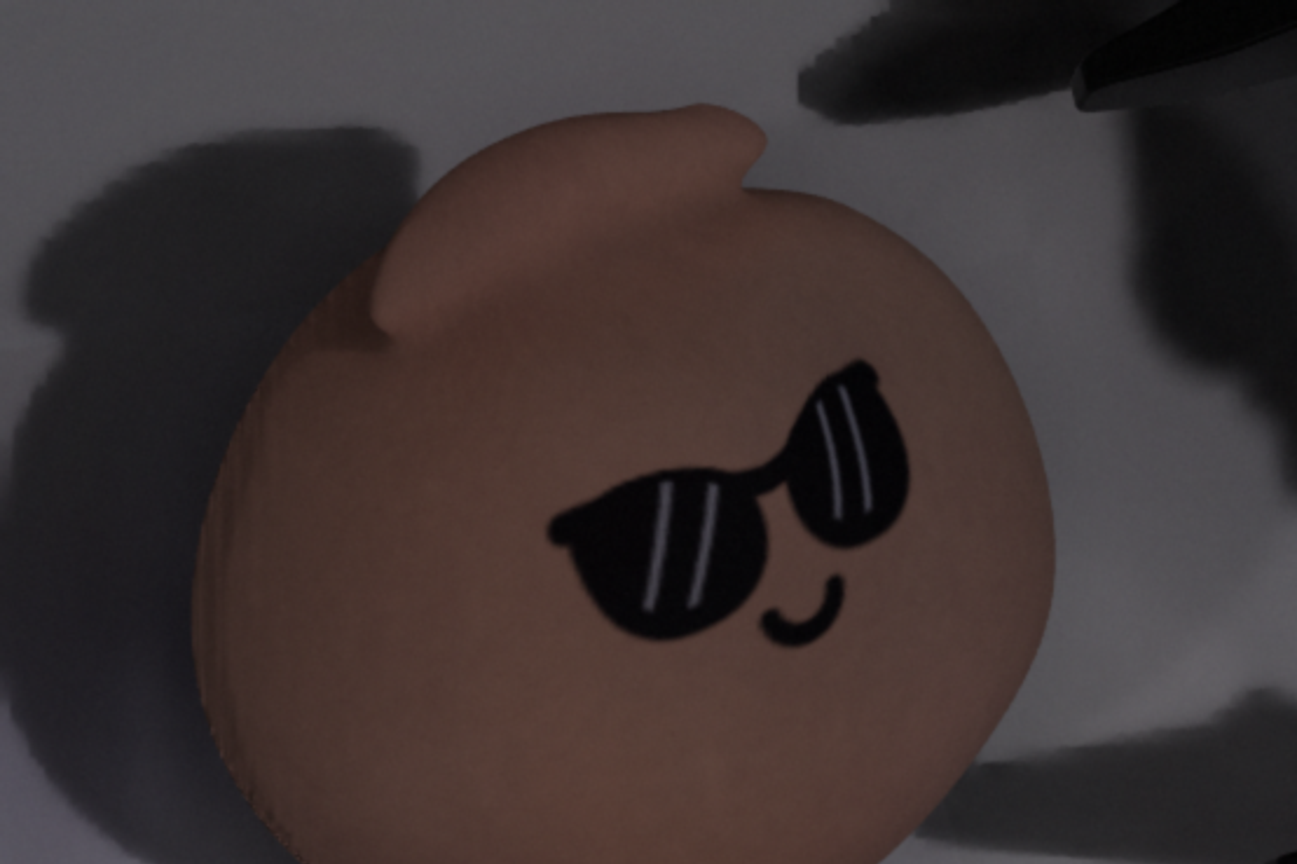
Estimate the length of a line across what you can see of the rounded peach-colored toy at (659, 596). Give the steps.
True size ≈ 8.1 cm
Edge pixels: (309, 316), (929, 812)
Size in pixels = √((929 − 309)² + (812 − 316)²) = 794 px
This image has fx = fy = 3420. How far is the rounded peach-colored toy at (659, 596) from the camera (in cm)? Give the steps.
Distance = focal length × true size / size in pixels = 3420 × 8.1 / 794 = 34.9 cm
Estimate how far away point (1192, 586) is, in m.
0.433
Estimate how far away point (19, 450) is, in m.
0.386
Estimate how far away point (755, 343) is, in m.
0.333
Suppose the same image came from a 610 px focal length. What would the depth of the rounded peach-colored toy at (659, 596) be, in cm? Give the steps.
Distance = focal length × true size / size in pixels = 610 × 8.1 / 794 = 6.2 cm
